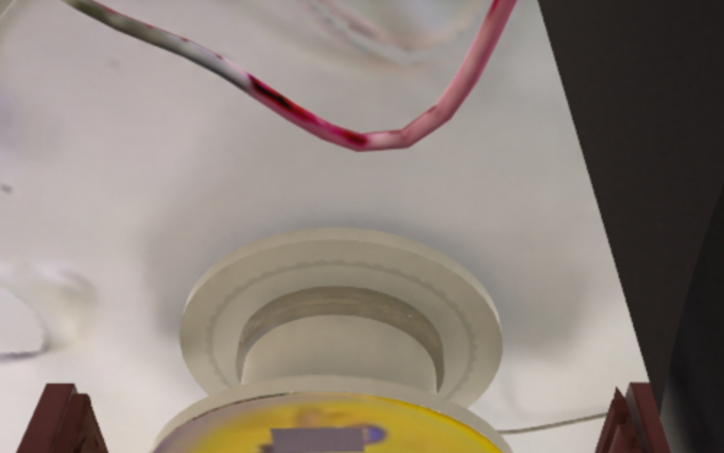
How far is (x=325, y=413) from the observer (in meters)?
0.097

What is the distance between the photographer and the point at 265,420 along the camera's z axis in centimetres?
9.8

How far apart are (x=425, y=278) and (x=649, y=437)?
37mm

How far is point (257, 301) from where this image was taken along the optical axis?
12.2 centimetres

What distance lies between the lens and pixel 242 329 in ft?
0.415

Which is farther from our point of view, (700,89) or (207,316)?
(207,316)

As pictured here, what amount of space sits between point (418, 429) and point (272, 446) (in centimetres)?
1.9

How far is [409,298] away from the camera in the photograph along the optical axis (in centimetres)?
12.1

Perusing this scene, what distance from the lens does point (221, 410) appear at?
0.097m

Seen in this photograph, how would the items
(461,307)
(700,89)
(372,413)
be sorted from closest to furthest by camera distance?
(700,89) < (372,413) < (461,307)

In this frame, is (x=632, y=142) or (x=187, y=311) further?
(x=187, y=311)

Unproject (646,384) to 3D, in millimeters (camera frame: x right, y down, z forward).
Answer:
(40, 22, 114)

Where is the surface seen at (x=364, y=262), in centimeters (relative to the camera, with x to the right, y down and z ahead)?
(0.0, 0.5, 11.6)

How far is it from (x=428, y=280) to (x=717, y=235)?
0.312ft

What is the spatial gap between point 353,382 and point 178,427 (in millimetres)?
23

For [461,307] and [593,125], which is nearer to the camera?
[593,125]

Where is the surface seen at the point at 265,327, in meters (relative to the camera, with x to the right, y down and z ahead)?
(-0.014, 0.015, 0.119)

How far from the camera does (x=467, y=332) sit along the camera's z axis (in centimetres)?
12.6

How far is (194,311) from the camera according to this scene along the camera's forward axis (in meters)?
0.124

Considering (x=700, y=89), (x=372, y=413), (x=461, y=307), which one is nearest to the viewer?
(x=700, y=89)

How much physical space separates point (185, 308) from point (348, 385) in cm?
3.9

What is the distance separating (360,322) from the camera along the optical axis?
11.6 centimetres
